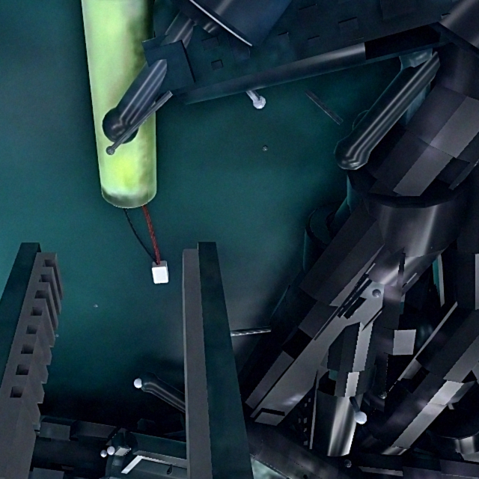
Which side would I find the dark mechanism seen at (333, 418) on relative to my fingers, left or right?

right

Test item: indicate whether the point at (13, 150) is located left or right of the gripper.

left

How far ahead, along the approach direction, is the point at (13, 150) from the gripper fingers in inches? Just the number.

1.6

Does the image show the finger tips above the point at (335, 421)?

yes

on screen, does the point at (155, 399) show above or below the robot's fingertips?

below

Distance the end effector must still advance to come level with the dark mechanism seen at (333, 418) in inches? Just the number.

0.4

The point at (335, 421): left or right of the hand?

right

